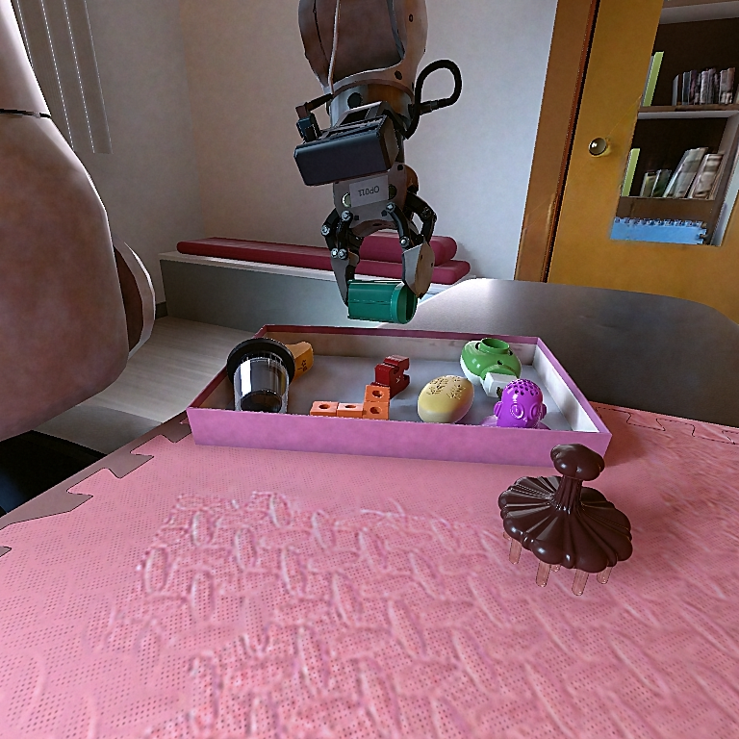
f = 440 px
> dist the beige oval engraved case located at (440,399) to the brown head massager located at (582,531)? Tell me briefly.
Around 15.0 centimetres, point to point.
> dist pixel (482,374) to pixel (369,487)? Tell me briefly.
Around 17.0 centimetres, point to point.
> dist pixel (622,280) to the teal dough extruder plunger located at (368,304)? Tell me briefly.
Around 183.1 centimetres, point to point.
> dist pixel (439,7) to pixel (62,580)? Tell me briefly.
Around 226.3 centimetres, point to point.
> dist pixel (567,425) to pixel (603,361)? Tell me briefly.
Around 24.3 centimetres, point to point.
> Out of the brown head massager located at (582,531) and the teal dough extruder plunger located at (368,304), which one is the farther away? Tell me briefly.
the teal dough extruder plunger
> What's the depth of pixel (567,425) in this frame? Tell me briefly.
Looks like 36.1 centimetres.
